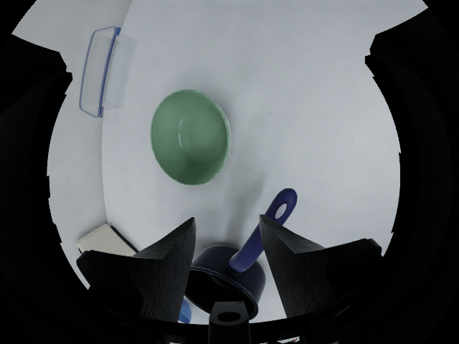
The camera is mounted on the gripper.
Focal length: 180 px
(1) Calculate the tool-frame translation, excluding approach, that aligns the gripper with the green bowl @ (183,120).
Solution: Left by 6.6 centimeters and up by 7.1 centimeters
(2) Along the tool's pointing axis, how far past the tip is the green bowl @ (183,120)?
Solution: 16.7 centimeters
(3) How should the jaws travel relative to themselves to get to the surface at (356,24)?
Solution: Right by 17.1 centimeters, up by 22.1 centimeters and forward by 7.3 centimeters
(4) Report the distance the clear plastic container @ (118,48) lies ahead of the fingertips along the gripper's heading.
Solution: 19.2 centimeters
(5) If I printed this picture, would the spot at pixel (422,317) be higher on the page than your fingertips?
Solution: No
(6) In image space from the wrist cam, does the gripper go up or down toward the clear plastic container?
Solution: Up
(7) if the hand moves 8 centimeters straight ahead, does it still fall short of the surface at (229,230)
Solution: Yes
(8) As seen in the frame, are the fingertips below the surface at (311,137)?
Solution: Yes
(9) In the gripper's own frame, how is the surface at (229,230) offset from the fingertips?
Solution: Right by 0.6 centimeters, down by 11.8 centimeters and forward by 15.3 centimeters
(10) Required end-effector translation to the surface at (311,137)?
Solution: Right by 11.0 centimeters, up by 5.3 centimeters and forward by 10.3 centimeters
